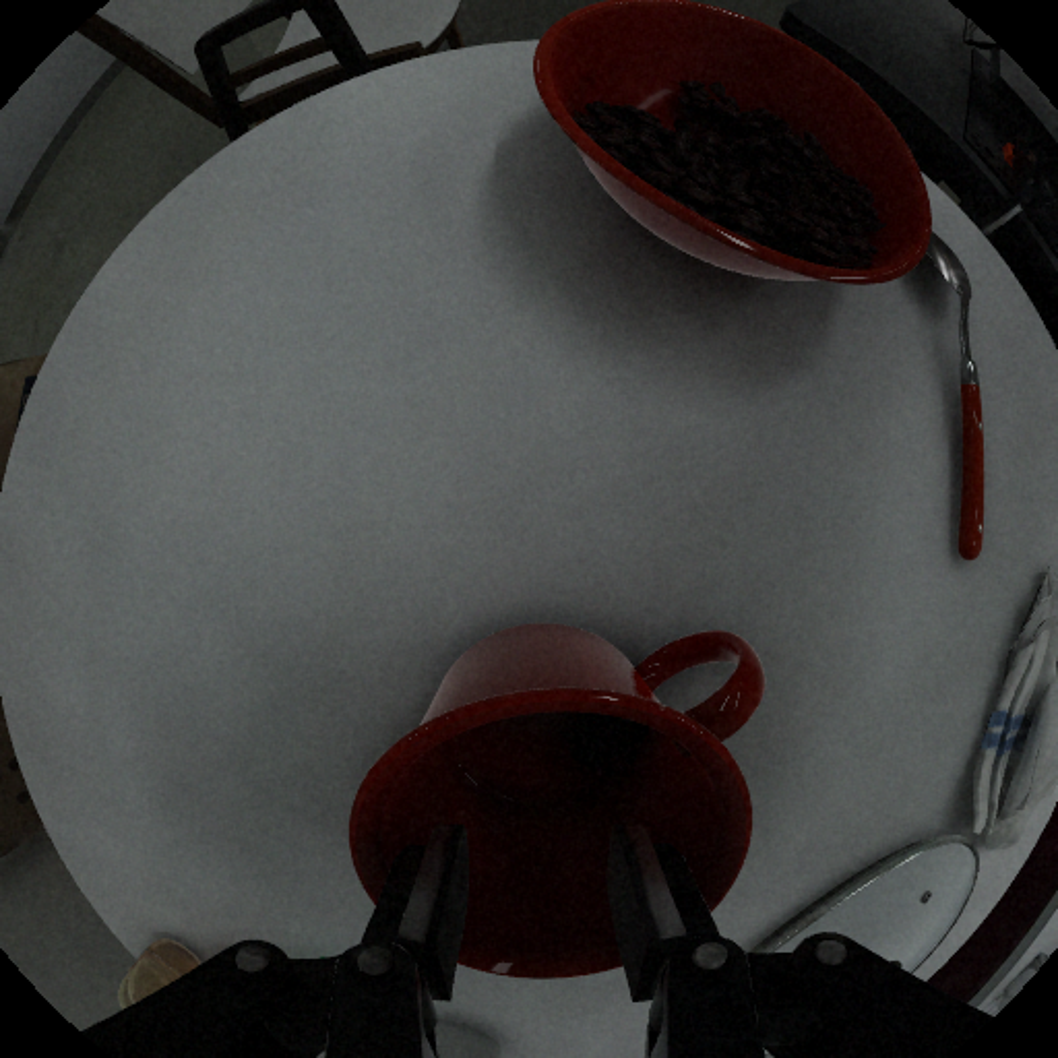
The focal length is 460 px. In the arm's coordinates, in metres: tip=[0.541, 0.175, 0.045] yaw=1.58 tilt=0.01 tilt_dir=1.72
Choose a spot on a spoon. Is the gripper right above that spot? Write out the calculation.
Spoon: pixel (968, 511)
Spot straight below the gripper: (533, 726)
Offset right in the image ≈ 0.211 m
Offset up in the image ≈ 0.082 m
Image right, in the arm's axes = (cos(yaw), sin(yaw)) = (cos(1.58), sin(1.58)) = (-0.009, 1.000)
Image up, in the arm's axes = (-sin(yaw), cos(yaw)) = (-1.000, -0.009)
Move = offset right × image right + offset up × image up = 0.211 × (-0.009, 1.000) + 0.082 × (-1.000, -0.009) = (-0.084, 0.210) m
New position = tip + move = (0.541, 0.175) + (-0.084, 0.210) = (0.457, 0.385) m
Length of the move = √((-0.084)² + 0.210²) = 0.226 m
Lined up (within 0.02 m)? 0.226 ≥ 0.02, so no
